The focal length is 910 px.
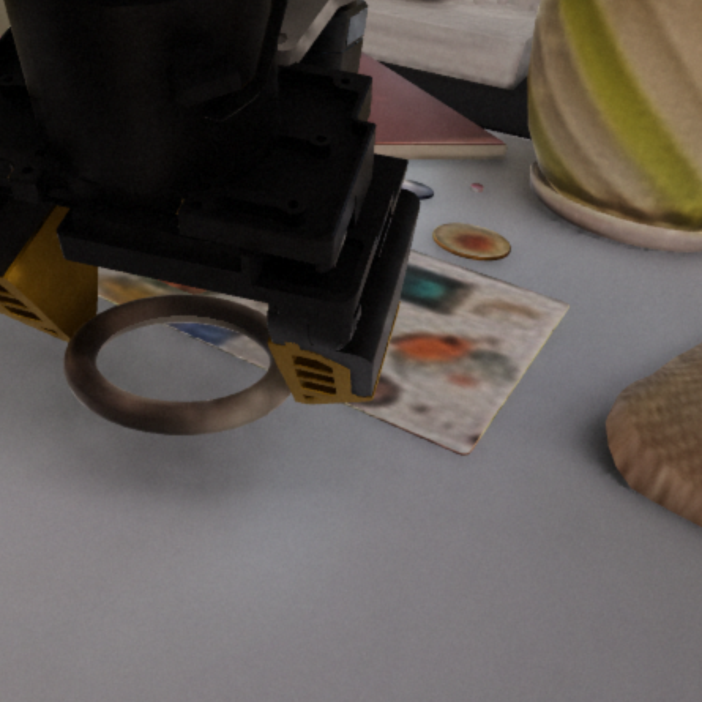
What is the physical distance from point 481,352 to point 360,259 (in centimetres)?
22.1

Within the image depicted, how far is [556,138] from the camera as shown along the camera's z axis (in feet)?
1.81

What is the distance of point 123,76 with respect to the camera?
17.2cm

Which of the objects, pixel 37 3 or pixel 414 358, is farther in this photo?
pixel 414 358

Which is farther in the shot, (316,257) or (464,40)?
(464,40)

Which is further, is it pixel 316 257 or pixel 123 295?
pixel 123 295

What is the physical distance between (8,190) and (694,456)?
0.26m

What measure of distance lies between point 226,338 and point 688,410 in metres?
0.19

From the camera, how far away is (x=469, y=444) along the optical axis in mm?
357

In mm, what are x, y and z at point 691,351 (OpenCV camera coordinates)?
(155, 0, 426)

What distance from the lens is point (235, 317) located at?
0.995 ft

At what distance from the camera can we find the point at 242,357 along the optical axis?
1.263 ft

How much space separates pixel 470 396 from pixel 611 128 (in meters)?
0.22

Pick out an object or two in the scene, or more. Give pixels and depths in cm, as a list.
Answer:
- pot saucer [590, 221]: 56.2 cm
- round beige orange disc [469, 248]: 51.6 cm
- brown ring [161, 308]: 30.1 cm

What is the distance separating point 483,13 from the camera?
1.09 meters

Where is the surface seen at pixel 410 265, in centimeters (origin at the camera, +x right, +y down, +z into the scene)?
(3.2, -4.6, 48.8)

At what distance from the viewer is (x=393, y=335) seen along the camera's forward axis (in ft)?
1.38

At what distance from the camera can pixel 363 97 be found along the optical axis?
0.22m
